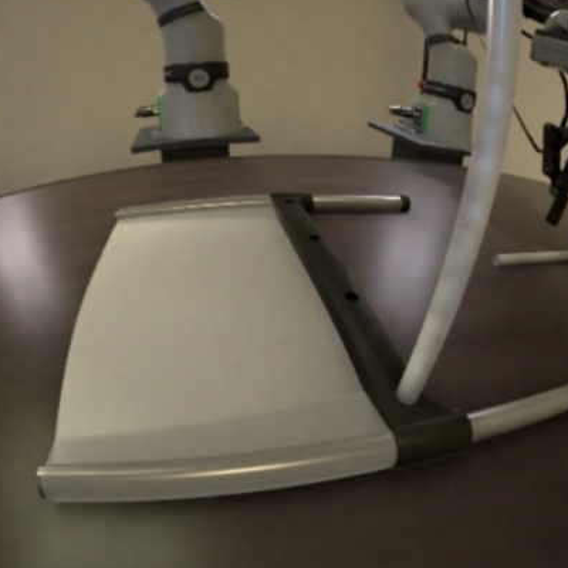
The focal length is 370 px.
Tell me whether the silver rod @ (524, 256) is closer to the camera than the spot at pixel (557, 472). Format: JSON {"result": false}
Depth to the spot at pixel (168, 227), please. Answer in m. Format: JSON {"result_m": 0.281}
For this image, is the spot at pixel (46, 331) less than 0.3 m away from the camera? Format: JSON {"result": true}
The spot at pixel (56, 402) is less than 0.06 m from camera, true? Format: JSON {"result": false}
Report the depth value at the spot at pixel (63, 182). Answer in m. Format: JSON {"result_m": 0.447}
In this picture, how far from the camera is the spot at pixel (213, 367) (m)? Format: JSON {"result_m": 0.161}
Give me the depth of the spot at pixel (550, 536). Answer in m. Format: JSON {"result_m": 0.108}
Find the distance between the spot at pixel (213, 367) and the silver rod @ (524, 256). Answer in m. Format: JSON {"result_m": 0.308}
